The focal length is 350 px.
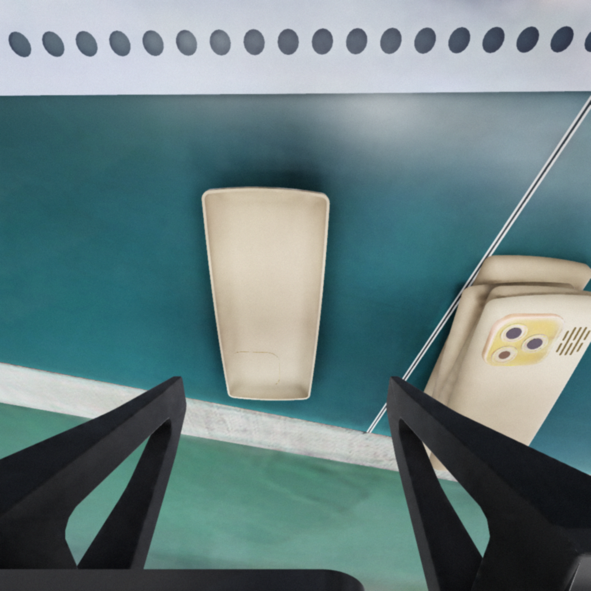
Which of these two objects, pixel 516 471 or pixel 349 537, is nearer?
pixel 516 471

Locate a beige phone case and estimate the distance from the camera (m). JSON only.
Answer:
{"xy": [279, 340], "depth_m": 0.207}

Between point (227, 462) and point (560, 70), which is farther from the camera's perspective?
point (227, 462)

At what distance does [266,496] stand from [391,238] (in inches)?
10.73

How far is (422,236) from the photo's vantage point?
0.558 feet

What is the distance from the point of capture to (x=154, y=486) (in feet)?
0.330

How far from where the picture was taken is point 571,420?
253 mm

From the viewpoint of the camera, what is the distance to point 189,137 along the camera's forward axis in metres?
0.145

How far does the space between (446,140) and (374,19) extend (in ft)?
0.173

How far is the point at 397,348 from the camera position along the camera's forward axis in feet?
0.698

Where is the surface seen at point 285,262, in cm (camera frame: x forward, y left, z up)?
(17.6, 0.5, 1.7)

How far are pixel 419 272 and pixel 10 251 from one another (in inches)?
8.11

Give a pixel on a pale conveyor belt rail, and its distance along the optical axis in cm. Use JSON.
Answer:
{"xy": [313, 436], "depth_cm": 26.4}

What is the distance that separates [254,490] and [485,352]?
0.251m

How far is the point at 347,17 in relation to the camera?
0.120 m

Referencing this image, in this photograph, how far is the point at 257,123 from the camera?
0.465 feet

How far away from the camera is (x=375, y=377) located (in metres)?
0.227

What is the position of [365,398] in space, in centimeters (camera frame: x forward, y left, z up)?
(23.9, -4.7, -7.0)

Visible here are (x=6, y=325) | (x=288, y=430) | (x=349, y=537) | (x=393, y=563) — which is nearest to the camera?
(x=6, y=325)
